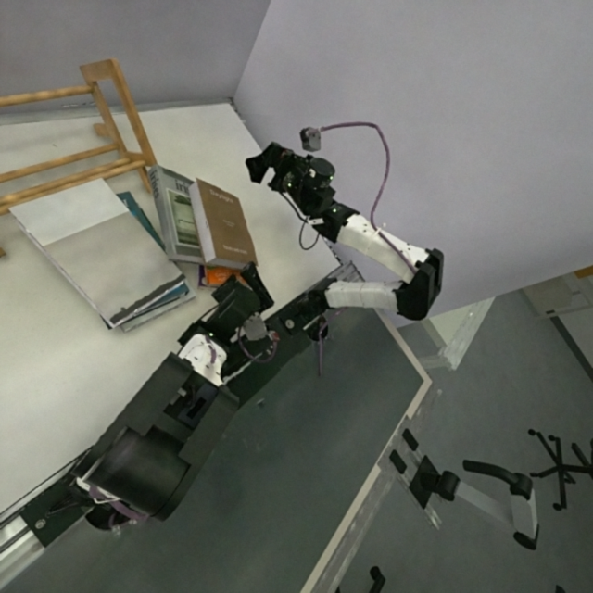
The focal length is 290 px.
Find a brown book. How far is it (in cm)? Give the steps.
Location: (220, 222)
Edges: (211, 184), (232, 268)
Size in pixels = sqrt((232 - 211)^2 + (268 - 184)^2) = 87 px
Physical size ≈ 21.6 cm
Distance from the camera = focal length * physical size / size in pixels = 290 * 21.6 / 87 = 72.0 cm
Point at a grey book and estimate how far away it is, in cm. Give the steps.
Location: (167, 189)
Edges: (168, 169), (191, 263)
Size in pixels = sqrt((191 - 168)^2 + (263 - 169)^2) = 97 px
Physical size ≈ 22.3 cm
Distance from the camera = focal length * physical size / size in pixels = 290 * 22.3 / 97 = 66.7 cm
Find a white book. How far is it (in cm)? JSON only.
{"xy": [192, 296], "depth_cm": 70.7}
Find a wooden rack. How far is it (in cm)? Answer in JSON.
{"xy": [132, 157], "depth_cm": 71.9}
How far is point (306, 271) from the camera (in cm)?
96.5
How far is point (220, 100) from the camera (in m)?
1.04
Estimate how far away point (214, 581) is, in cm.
57.5
